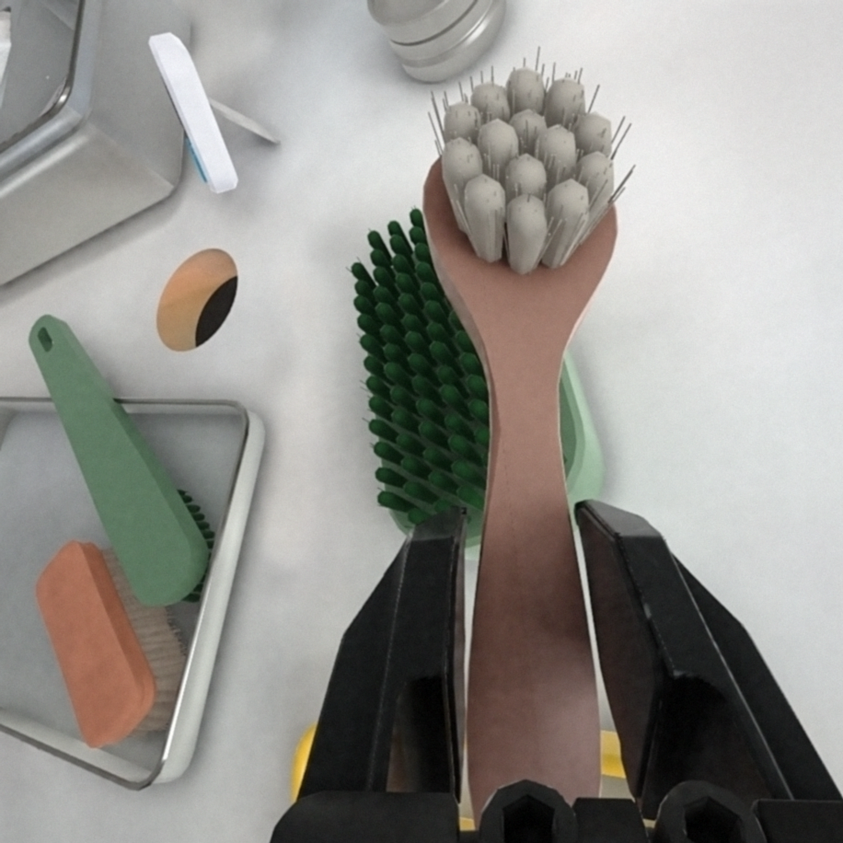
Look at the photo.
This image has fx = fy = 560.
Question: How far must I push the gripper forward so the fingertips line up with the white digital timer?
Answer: About 19.9 cm

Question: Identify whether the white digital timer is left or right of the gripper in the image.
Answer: Left

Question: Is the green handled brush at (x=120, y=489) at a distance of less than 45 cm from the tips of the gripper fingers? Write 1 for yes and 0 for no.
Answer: 1

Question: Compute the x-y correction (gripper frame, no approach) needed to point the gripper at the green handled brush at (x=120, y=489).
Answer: 16.8 cm to the left, 6.5 cm down

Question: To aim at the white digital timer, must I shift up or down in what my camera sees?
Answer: Up

